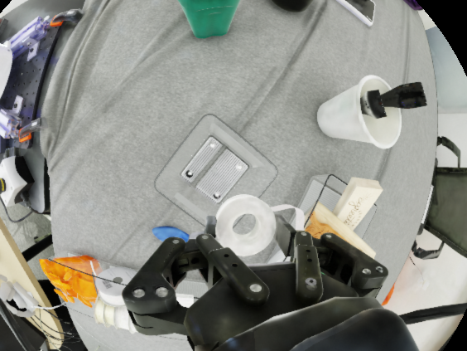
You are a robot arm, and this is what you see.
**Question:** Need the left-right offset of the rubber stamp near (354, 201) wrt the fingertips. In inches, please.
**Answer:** 6.4 inches to the right

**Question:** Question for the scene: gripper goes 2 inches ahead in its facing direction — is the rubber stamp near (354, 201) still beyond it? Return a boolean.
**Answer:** false

